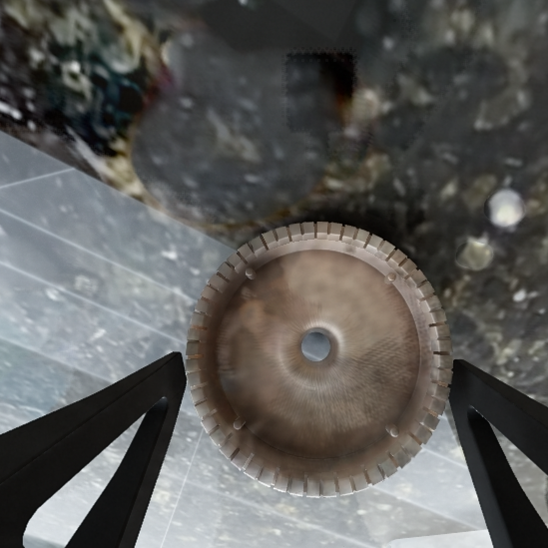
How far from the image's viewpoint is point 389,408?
9.9 cm

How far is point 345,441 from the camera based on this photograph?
0.099 m

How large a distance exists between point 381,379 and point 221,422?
0.161ft

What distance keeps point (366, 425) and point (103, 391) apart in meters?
0.072

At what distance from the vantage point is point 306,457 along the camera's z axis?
0.326ft

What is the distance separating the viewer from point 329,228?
106mm

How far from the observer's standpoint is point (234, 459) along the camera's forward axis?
9.5 centimetres

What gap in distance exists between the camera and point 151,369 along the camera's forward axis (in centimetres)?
9.8

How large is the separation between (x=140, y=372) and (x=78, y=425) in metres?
0.027

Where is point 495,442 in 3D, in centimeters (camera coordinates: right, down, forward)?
(6.3, 4.7, 8.9)

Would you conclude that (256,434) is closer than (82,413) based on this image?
No

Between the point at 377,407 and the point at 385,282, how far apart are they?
38mm

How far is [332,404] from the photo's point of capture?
0.101 metres

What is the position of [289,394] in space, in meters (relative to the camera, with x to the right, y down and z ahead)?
(0.006, 0.037, 0.103)

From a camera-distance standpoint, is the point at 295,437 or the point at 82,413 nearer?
the point at 82,413

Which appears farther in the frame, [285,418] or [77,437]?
[285,418]

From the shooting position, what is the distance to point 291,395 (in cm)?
10.2
